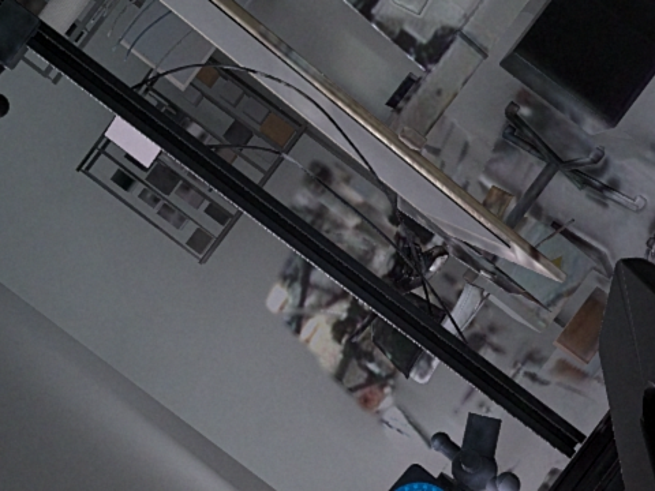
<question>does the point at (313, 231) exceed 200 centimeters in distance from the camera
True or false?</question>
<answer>false</answer>
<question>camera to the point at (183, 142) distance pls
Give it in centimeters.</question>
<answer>approximately 141 centimeters</answer>
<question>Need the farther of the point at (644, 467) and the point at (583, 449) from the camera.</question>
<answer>the point at (583, 449)</answer>
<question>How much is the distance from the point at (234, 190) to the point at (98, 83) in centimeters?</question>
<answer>approximately 23 centimeters</answer>
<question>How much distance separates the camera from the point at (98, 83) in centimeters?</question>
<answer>approximately 139 centimeters</answer>
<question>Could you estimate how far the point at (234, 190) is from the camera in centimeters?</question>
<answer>approximately 142 centimeters</answer>
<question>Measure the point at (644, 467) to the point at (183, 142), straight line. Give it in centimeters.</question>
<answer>approximately 133 centimeters</answer>
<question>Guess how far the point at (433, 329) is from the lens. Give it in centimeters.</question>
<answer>approximately 145 centimeters</answer>
